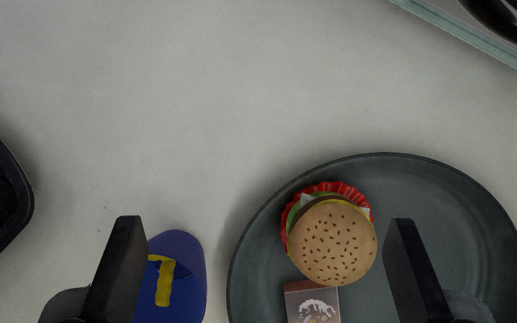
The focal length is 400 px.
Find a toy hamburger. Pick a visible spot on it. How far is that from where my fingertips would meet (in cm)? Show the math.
Where the fingertips would meet: at (263, 206), depth ≈ 14.9 cm
Toy hamburger: at (321, 229), depth ≈ 28.4 cm
Forward = object depth − fingertip depth = 28.4 − 14.9 = 13.5 cm
Right of the fingertips ≈ 4.3 cm
Down from the fingertips ≈ 3.2 cm
Distance = √(forward² + right² + down²) = √(13.5² + 4.3² + 3.2²) = 14.5 cm
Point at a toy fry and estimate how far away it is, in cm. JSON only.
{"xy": [169, 266], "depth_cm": 34.3}
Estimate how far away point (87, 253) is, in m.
0.369
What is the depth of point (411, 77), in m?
0.332
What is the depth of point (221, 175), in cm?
35.2
